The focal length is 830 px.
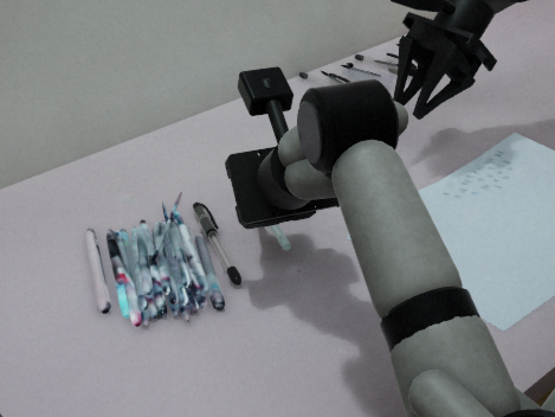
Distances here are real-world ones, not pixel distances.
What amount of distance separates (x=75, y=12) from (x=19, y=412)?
48.0 cm

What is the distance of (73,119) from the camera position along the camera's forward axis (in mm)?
1016

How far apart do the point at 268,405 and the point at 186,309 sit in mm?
136

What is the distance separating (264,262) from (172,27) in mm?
377

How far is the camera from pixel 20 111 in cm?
96.7

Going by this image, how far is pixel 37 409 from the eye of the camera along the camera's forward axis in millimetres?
684

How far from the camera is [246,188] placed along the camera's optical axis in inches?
29.46

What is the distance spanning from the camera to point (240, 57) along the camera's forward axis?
114.7 centimetres

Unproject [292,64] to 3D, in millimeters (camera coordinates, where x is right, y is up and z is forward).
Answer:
(23, 212, 1217)

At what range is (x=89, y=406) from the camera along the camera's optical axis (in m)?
0.68

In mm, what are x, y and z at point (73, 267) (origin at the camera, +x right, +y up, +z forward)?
(-205, -59, 844)

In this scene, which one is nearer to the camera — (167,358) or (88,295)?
(167,358)

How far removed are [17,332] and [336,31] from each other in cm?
69.6

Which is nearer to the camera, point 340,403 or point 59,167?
point 340,403

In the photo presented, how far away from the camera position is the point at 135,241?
2.785 ft

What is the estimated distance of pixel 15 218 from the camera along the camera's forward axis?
36.35 inches

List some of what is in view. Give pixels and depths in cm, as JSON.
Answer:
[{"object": "pen", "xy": [213, 280], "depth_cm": 80.0}]

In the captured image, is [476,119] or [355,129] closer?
[355,129]
